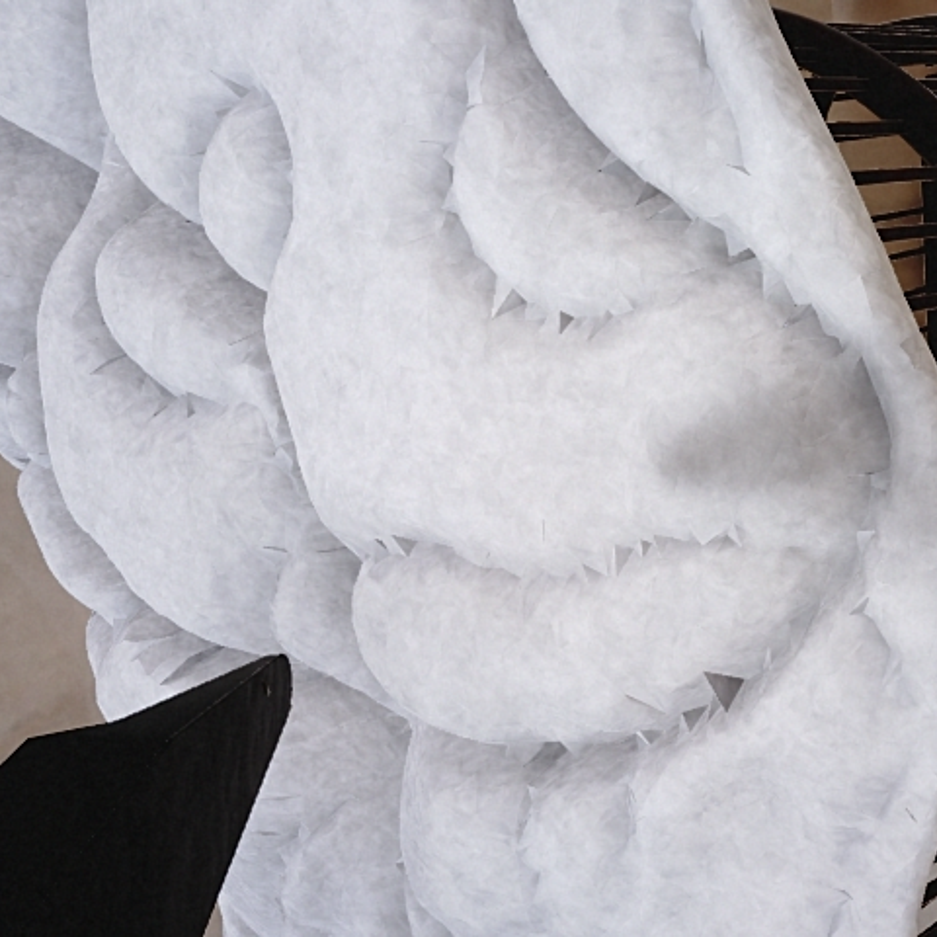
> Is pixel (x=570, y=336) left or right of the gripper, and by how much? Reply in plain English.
Laterally, pixel (x=570, y=336) lies away from the gripper tips by 9mm left.
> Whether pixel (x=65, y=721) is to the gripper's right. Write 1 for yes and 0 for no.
0
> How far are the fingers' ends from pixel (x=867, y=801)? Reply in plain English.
Straight-line range from the fingertips to pixel (x=867, y=801): 76mm.
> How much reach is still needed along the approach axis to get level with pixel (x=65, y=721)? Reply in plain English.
The approach depth from the fingertips to pixel (x=65, y=721) is about 302mm.
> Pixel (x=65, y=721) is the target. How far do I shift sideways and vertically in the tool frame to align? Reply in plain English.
The sideways and vertical offset from the gripper's axis to pixel (x=65, y=721) is 235mm left and 161mm down.
